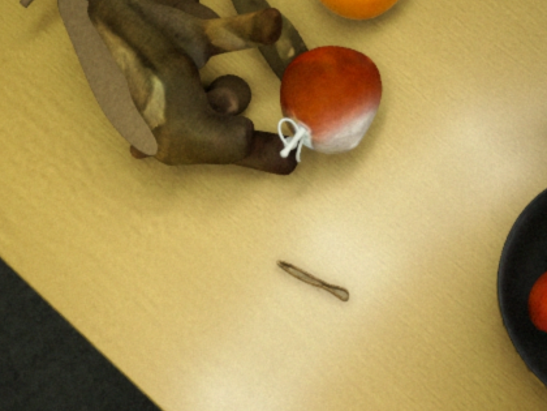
Check: point <158, 68> nearer than 40 centimeters to camera? Answer in JSON. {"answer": false}
Using depth, how far is point <198, 145> from the rounded red toy at <313, 93>? (Unit: centimetres) Answer in JSON. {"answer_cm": 8.6}
Depth reading at the rounded red toy at <313, 93>? (Unit: centimetres) Answer in JSON. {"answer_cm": 85.2}
How far from the camera would you say point <198, 145> is? (Unit: centimetres) Answer in JSON. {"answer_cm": 86.0}
From where this photo was taken, how far away is point <116, 245>? (Unit: centimetres) Answer in JSON. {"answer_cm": 90.3}
What depth does the camera see point <0, 219> at? (Unit: centimetres) Answer in JSON. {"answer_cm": 91.5}
Work out how far point <261, 219> is from the camera's viewpoint. (Unit: centimetres) Answer in JSON. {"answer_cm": 90.3}
What is the depth value of point <155, 110>? (Unit: centimetres) Answer in JSON. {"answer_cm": 85.6}
